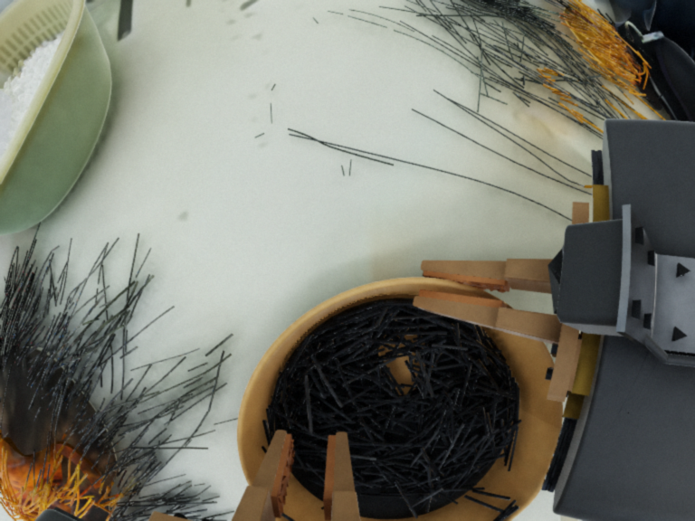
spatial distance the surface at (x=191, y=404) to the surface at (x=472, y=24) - 31.1 centimeters
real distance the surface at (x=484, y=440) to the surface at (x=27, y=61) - 43.4 centimeters
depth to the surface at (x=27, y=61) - 16.2 centimeters
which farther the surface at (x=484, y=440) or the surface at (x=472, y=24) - the surface at (x=472, y=24)
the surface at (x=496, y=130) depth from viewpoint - 17.9 centimeters
